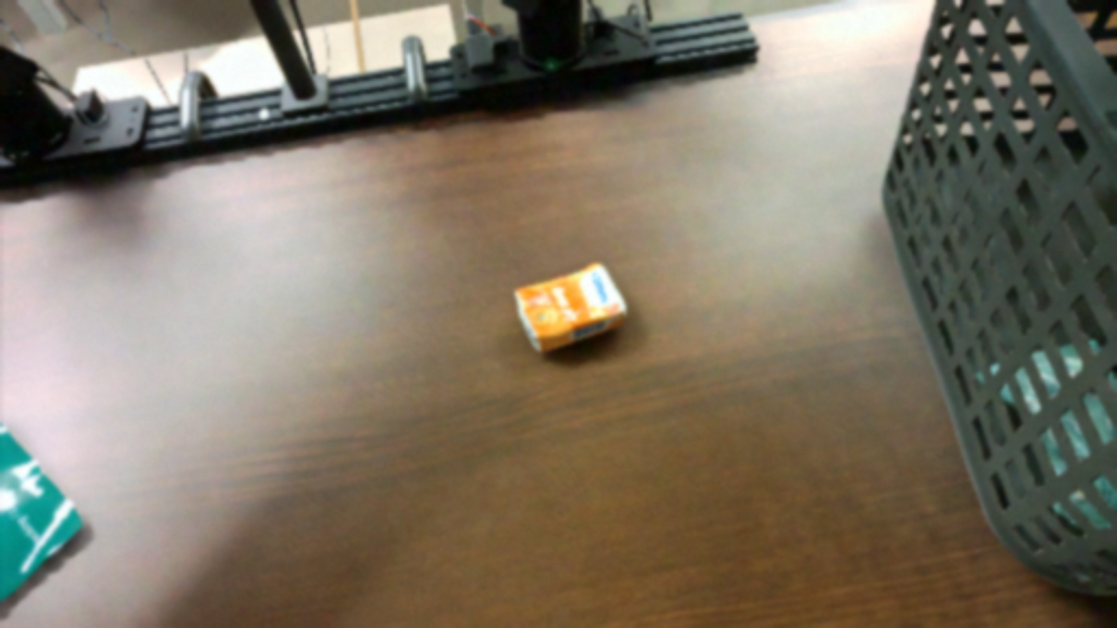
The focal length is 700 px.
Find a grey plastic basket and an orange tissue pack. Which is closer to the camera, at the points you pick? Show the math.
Grey plastic basket: at (1019, 275), depth ~ 37.3 cm
Orange tissue pack: at (559, 321), depth ~ 52.9 cm
Compare the depths: 37.3 < 52.9
Answer: grey plastic basket
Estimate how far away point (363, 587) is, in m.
0.461
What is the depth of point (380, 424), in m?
0.523
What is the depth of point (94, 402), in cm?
54.8
